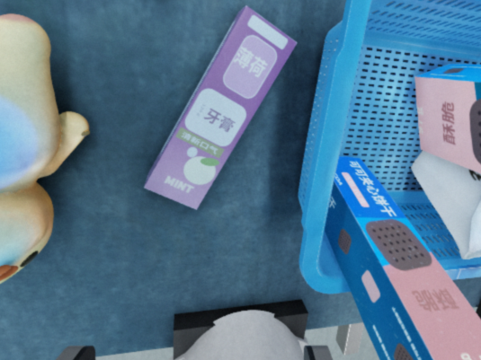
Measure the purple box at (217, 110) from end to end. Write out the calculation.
Physical size ≈ 18.3 cm
Edges: (165, 197), (270, 23)
Apparent size = √((270 − 165)² + (197 − 23)²) = 203 px
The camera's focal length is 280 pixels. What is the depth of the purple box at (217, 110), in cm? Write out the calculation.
Distance = focal length × physical size / apparent size = 280 × 18.3 / 203 = 25.2 cm
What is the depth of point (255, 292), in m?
0.364
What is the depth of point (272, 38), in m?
0.241
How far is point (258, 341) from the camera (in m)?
0.318
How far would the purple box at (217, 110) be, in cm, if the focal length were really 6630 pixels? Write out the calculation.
Distance = focal length × physical size / apparent size = 6630 × 18.3 / 203 = 597.7 cm
